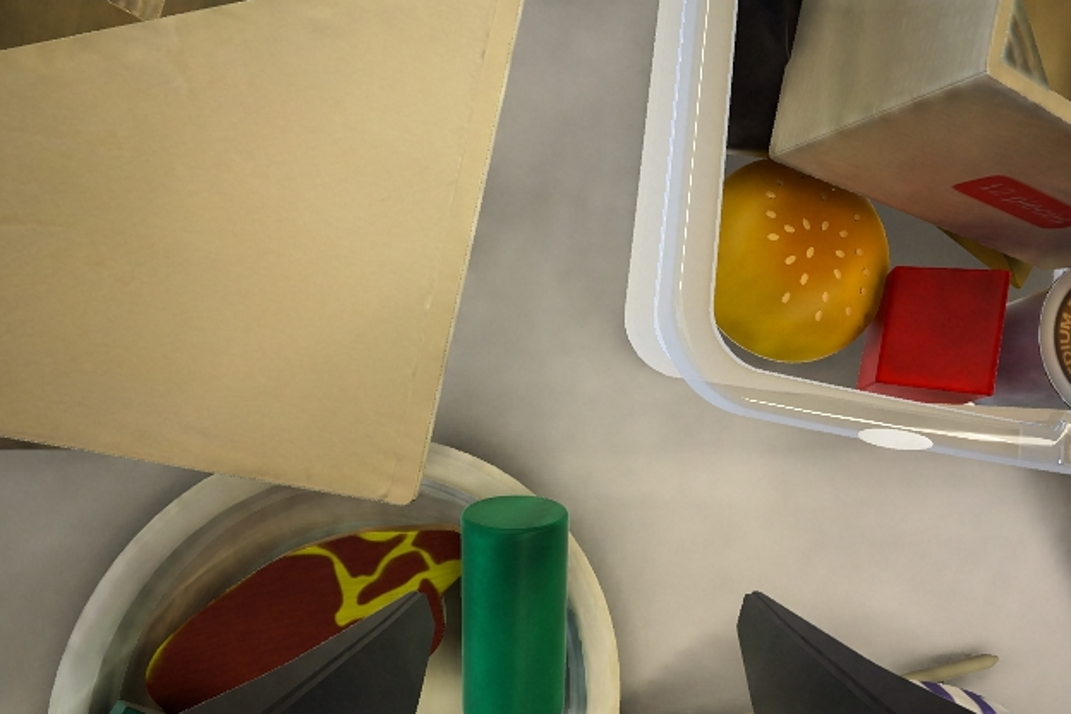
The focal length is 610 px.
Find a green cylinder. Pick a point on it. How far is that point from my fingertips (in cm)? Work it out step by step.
Where the fingertips would meet: pixel (585, 607), depth ≈ 11.3 cm
Green cylinder: pixel (536, 531), depth ≈ 15.7 cm
Ahead = object depth − fingertip depth = 15.7 − 11.3 = 4.4 cm
Right of the fingertips ≈ -1.3 cm
Down from the fingertips ≈ -0.5 cm
Total distance = √(ahead² + right² + down²) = √(4.4² + (-1.3)² + (-0.5)²) = 4.6 cm
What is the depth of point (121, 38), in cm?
6.6
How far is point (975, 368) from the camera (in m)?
0.186
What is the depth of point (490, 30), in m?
0.073
